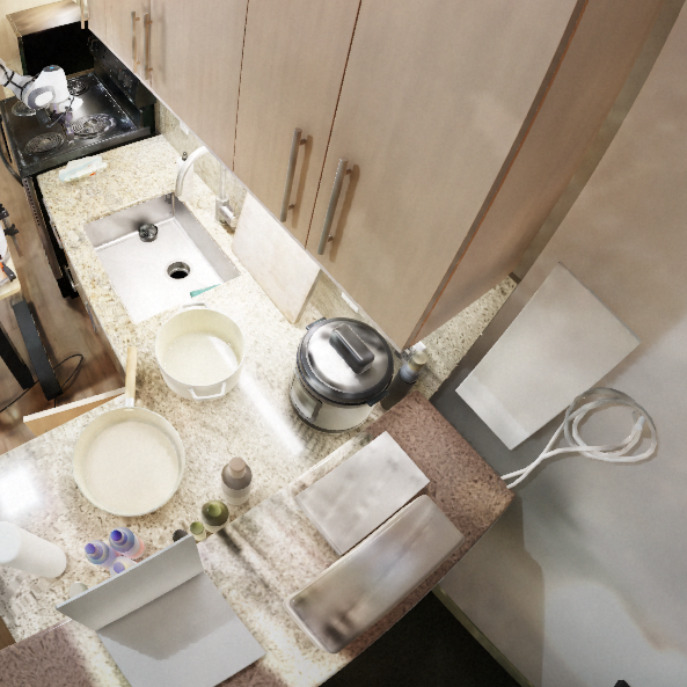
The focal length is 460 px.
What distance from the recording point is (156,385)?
120.0cm

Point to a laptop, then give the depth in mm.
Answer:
[180, 655], 749 mm

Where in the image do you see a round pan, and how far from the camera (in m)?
(129, 477), 1.040 m

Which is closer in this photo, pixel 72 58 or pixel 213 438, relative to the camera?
pixel 213 438

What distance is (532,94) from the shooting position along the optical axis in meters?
0.356

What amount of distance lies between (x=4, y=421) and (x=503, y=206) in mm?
2264

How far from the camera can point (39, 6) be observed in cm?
186.7

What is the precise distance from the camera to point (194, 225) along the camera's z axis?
5.350ft

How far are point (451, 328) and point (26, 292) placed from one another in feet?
7.637

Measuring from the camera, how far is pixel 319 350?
111.1cm

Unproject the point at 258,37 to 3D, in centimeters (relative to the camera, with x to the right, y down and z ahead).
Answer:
(-12.5, -46.8, 59.3)

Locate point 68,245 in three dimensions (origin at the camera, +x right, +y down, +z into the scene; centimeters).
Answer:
(-95.0, -32.3, 137.8)

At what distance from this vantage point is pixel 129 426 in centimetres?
111.0

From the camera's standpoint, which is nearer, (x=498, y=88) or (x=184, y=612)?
(x=498, y=88)

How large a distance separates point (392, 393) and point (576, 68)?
97.5cm

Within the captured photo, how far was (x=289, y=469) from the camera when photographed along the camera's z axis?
45.81 inches

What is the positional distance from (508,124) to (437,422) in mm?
908

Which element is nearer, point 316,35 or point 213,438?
point 316,35

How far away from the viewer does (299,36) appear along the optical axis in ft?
1.745
